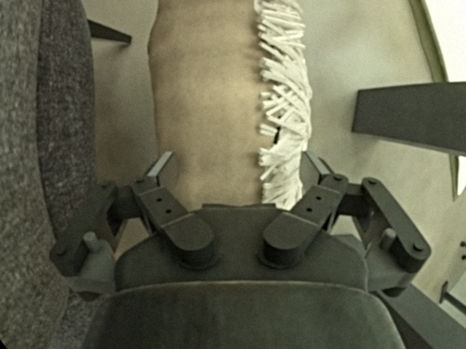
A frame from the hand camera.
**How far does the hand have to reach forward to get level with pixel x=85, y=103 in mm?**
52 mm

**Estimate how far pixel x=85, y=103 sits to the left or right of the gripper tips. Measure in mm.**
164 mm left

**To aim at pixel x=90, y=106, must I shift up or down in what my camera sees?**
Up

**How far left or right of the fingertips is pixel x=92, y=102 in mm?**
174 mm left

**find the forward offset of pixel x=92, y=102 from the fingertips along the gripper's axis
Measure in mm.**
78 mm

**Side of pixel x=90, y=106 with respect to the end effector: left or right?**
Left

